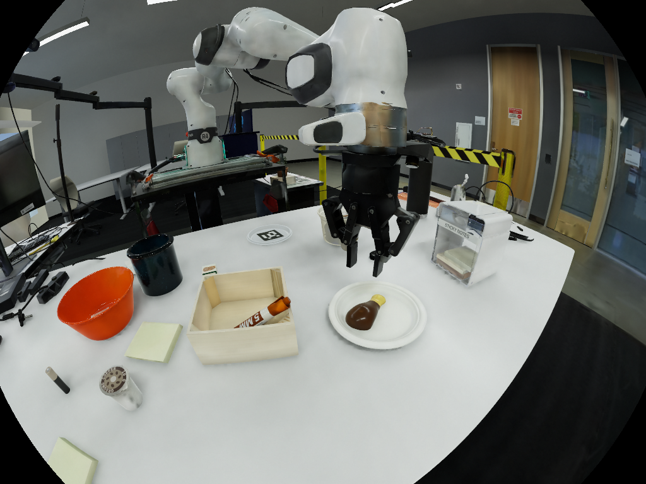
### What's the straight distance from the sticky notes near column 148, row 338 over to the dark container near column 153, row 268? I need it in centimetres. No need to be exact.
14 cm

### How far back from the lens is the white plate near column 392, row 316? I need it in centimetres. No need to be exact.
35 cm

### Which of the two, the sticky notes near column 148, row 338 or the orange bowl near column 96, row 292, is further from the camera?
the orange bowl

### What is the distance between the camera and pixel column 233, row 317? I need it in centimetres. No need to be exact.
35 cm

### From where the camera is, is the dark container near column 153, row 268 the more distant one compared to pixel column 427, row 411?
yes

